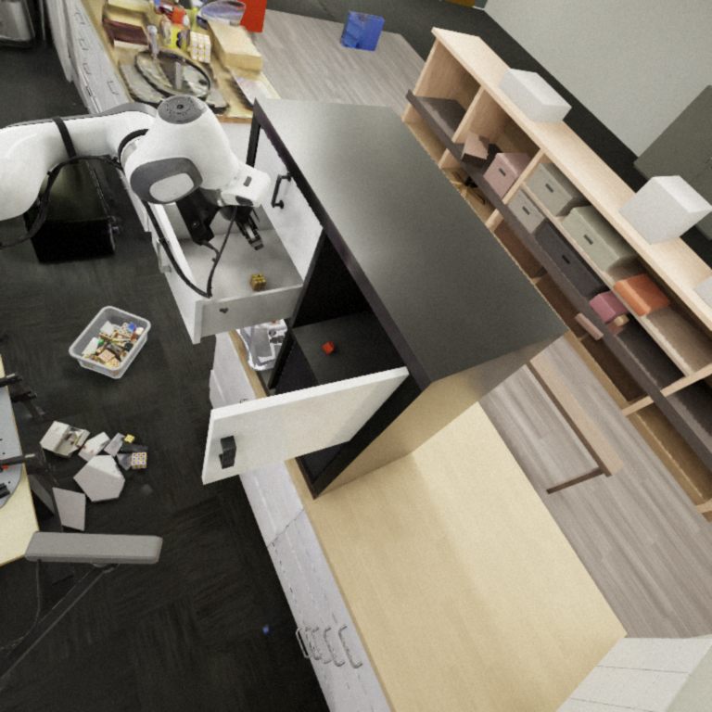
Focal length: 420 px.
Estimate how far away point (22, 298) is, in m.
2.210
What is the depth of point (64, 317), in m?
2.233
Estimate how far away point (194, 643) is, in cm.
170.3
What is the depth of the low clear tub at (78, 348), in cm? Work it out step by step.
True size: about 34.2 cm
Edges: (90, 369), (129, 313)
Size in the image = sqrt((129 - 90)^2 + (369 - 313)^2) = 68 px
Distance = focal length * true size / size in the image = 420 * 34.2 / 68 = 211.2 cm
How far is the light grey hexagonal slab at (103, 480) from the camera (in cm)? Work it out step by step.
True size: about 21.9 cm
Edges: (88, 461), (117, 498)
Size in the image = sqrt((117 - 88)^2 + (498 - 461)^2) = 47 px
Distance = focal length * true size / size in the image = 420 * 21.9 / 47 = 195.7 cm
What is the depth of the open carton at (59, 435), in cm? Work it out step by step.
True size: about 15.4 cm
Edges: (48, 429), (79, 447)
Size in the image = sqrt((79 - 48)^2 + (447 - 429)^2) = 36 px
Distance = focal length * true size / size in the image = 420 * 15.4 / 36 = 179.7 cm
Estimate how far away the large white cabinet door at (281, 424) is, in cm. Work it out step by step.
True size: about 33.8 cm
Edges: (206, 447), (394, 390)
Size in the image = sqrt((394 - 206)^2 + (447 - 390)^2) = 196 px
Distance = focal length * true size / size in the image = 420 * 33.8 / 196 = 72.4 cm
